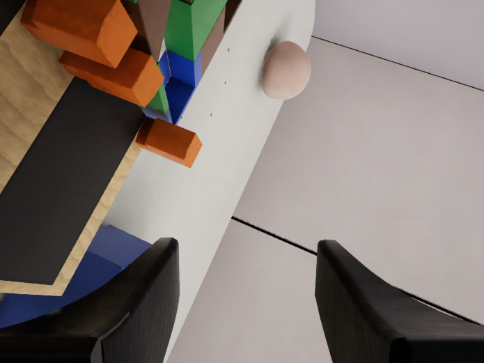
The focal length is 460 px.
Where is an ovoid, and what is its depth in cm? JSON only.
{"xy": [284, 82], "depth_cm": 50.4}
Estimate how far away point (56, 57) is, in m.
0.13
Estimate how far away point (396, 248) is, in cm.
64.6
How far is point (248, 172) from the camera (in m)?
0.66
